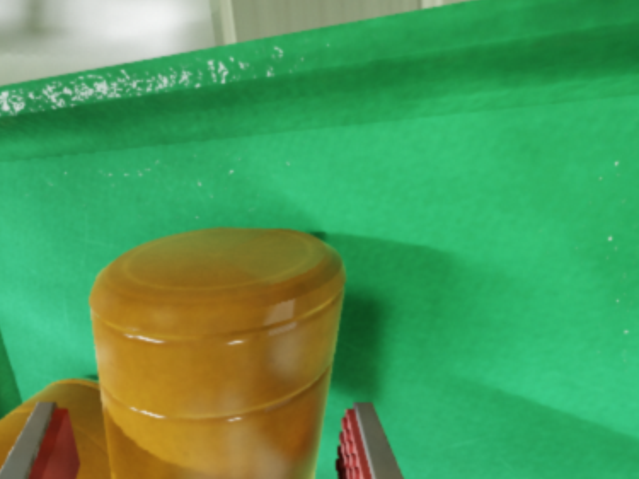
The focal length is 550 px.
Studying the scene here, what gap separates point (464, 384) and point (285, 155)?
0.266 feet

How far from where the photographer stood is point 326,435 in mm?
177

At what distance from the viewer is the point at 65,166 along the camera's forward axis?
0.563 ft

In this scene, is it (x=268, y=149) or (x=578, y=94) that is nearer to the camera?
(x=578, y=94)

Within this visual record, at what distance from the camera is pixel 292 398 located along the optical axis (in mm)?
125

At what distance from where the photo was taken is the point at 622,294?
0.143 m

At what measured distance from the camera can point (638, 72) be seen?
4.92 inches

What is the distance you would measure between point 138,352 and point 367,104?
0.079m

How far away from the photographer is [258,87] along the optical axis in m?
0.132

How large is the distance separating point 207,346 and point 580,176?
93 millimetres

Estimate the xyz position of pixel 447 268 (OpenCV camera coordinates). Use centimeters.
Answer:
(3.3, 0.8, 15.1)

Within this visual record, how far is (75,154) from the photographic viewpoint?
169 mm

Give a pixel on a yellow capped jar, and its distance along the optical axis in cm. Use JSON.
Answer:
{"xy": [241, 329], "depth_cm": 11.1}

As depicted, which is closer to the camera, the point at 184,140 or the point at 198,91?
the point at 198,91

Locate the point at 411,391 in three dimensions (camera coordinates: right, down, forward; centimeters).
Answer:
(2.6, 4.5, 16.5)

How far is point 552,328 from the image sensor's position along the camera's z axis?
14.9 centimetres

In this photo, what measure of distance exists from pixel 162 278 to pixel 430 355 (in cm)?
8.0

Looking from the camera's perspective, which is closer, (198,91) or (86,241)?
(198,91)
